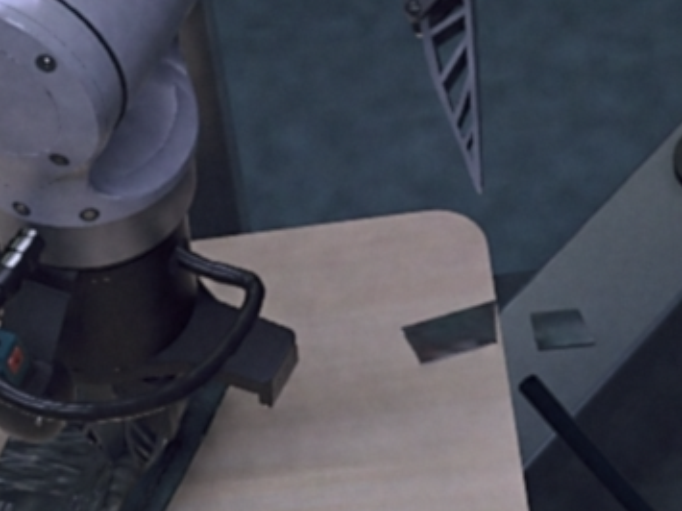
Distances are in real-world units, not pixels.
Question: Tell me the distance between point (650, 460) and point (87, 83).
Answer: 1.09 m

Question: So how far away from us is point (460, 506) in this picture?
Answer: 1.27 m

Question: Tell me the distance from the camera to point (139, 33).
Answer: 1.01 m

Question: Give me the depth of point (650, 460).
Answer: 2.03 m

Question: From the viewpoint of this shot, is point (233, 471) under 2.1 m away?
Answer: yes

Question: Give me the depth of point (87, 83).
Answer: 1.00 m

Question: What's the camera's distance to point (227, 473)?
Answer: 1.29 m

Question: Quick sanity check: point (419, 72) more than 1 m out from the camera?
Answer: yes

